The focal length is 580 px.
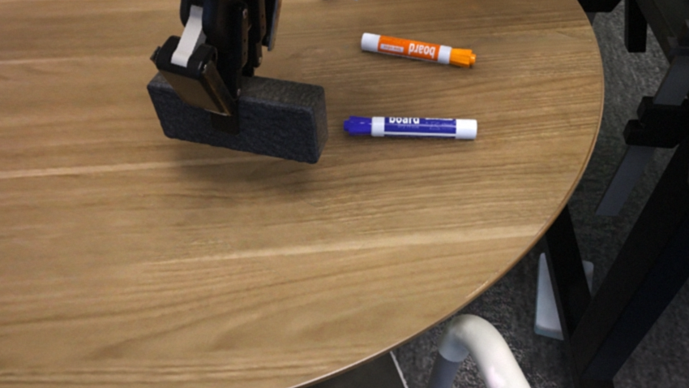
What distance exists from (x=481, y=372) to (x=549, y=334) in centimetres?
77.2

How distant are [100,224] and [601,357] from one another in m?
0.824

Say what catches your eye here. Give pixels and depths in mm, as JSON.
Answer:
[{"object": "grey block", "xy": [272, 130], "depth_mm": 412}, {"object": "blue marker", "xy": [434, 127], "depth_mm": 525}, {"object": "orange marker", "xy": [400, 47], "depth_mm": 611}]

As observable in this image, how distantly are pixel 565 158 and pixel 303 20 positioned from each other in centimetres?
33.6

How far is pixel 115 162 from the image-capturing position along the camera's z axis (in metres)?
0.527

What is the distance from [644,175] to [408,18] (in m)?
1.077

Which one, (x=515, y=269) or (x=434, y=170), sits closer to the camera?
(x=434, y=170)

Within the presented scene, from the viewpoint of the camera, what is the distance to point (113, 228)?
0.476 m

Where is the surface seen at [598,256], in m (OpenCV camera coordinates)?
(0.582, 0.142, 1.316)

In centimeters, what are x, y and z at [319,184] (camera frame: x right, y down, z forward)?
(-2.1, -0.8, 50.2)

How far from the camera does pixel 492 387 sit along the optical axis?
0.418 metres

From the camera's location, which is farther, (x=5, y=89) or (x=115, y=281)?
(x=5, y=89)

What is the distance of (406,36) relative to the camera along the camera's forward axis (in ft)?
2.125

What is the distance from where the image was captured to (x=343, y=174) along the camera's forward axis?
0.510 meters

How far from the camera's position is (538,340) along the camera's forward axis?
1.180 meters

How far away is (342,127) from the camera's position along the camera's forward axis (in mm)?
551

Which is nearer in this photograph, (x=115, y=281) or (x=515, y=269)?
(x=115, y=281)

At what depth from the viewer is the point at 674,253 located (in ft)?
2.410
